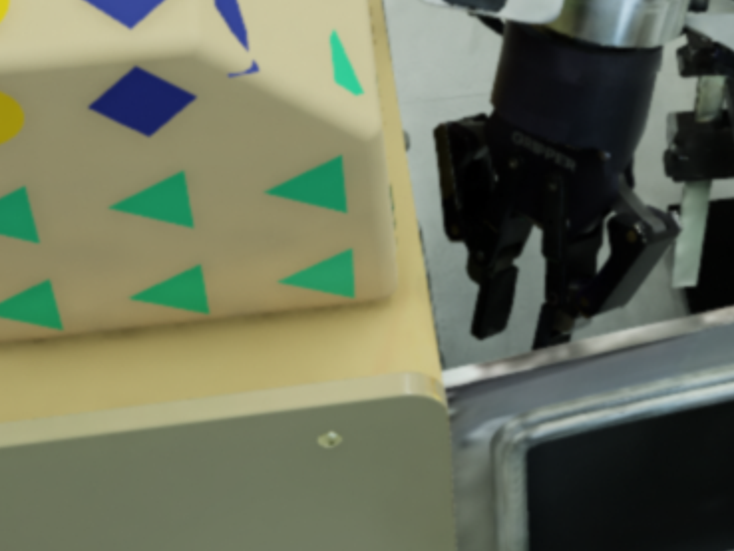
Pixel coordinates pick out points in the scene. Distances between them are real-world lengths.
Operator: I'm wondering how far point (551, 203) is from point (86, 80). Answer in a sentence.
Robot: They're about 31.3cm apart.
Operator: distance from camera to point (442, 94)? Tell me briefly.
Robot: Roughly 242.6cm from the viewpoint.
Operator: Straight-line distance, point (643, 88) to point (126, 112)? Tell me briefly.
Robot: Approximately 29.9cm.
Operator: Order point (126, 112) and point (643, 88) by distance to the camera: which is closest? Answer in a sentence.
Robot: Point (126, 112) is closer.
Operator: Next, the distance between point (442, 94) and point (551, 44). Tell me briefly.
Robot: Just about 132.5cm.
